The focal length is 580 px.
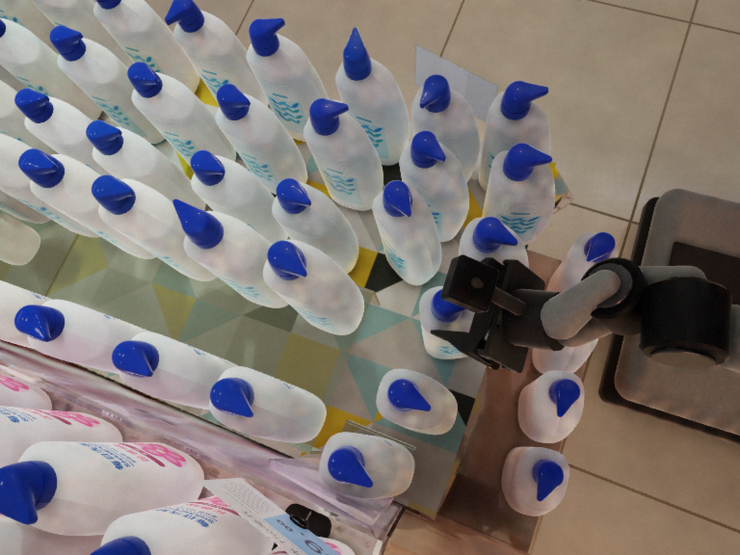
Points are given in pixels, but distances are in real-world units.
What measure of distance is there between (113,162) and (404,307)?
1.489 ft

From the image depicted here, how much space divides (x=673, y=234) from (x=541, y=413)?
25.59 inches

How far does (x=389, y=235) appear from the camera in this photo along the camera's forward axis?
717 mm

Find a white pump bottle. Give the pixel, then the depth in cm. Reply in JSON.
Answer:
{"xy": [330, 131], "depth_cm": 73.2}

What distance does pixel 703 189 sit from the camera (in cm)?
142.4

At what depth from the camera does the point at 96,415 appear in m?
0.654

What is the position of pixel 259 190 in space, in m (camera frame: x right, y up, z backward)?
(-0.149, 0.117, -0.780)

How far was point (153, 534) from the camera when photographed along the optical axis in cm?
41.9

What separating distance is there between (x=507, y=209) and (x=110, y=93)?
60.3cm

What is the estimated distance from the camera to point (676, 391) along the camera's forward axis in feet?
3.670

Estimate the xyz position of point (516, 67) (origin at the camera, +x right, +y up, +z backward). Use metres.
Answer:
(0.400, 0.571, -1.577)

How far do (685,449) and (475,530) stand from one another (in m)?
0.644

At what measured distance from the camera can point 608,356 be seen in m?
1.263

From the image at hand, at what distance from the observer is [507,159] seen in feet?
2.208

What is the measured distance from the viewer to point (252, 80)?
0.901 meters

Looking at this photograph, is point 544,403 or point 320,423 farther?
point 544,403

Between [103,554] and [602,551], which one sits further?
[602,551]

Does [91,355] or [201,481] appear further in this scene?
[91,355]
